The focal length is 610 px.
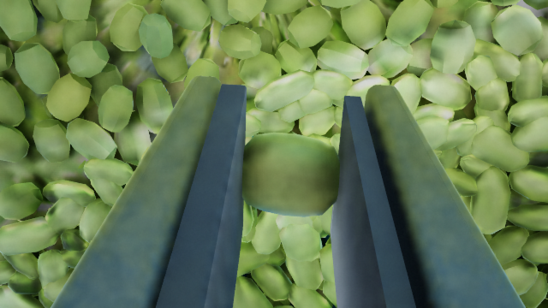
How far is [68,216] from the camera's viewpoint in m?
0.173

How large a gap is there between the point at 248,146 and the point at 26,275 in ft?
0.428

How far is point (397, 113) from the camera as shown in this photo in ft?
0.217

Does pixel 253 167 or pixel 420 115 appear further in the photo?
pixel 420 115

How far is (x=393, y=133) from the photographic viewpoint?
0.203 ft

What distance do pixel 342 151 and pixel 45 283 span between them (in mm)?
136

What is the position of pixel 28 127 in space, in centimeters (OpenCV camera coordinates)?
(-7.1, -0.8, 17.7)

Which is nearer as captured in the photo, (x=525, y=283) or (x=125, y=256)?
(x=125, y=256)

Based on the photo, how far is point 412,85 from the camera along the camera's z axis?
6.46 inches

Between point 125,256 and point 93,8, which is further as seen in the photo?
point 93,8

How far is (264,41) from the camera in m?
0.172

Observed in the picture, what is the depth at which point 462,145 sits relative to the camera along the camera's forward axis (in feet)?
0.534

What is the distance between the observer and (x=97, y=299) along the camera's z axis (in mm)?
38

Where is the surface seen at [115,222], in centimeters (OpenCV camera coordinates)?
(-1.2, 0.5, 4.5)

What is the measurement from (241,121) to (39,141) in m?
0.122

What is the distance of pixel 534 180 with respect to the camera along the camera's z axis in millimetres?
159

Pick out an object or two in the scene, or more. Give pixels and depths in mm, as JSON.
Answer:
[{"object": "loose green bean", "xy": [276, 186], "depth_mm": 74}]

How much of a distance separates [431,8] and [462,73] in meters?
0.022
